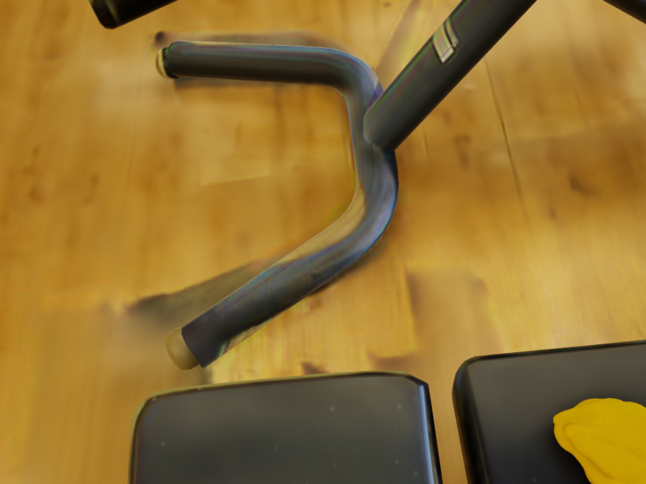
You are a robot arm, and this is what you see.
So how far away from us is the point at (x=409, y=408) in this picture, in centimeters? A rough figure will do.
I'd estimate 51 centimeters.

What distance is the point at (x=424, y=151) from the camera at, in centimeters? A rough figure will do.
Looks like 124 centimeters.

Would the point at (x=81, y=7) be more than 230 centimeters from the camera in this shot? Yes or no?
No

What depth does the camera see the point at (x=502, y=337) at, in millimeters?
Approximately 1034 millimeters.

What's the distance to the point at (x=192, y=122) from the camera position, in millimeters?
The point at (x=192, y=122) sits about 1369 millimeters away.

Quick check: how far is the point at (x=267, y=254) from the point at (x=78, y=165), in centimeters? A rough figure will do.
Somewhere around 44 centimeters.

